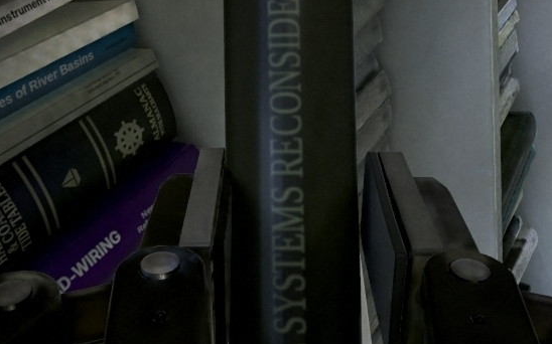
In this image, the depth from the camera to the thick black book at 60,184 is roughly 35.7 cm.
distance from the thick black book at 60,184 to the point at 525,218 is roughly 95.3 cm
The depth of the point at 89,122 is 37.2 cm.
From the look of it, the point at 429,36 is 65.7 cm from the camera.
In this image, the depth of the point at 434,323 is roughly 7.2 cm.
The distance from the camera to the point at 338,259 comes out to 10.8 cm.
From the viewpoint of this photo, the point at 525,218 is 111.2 cm away.
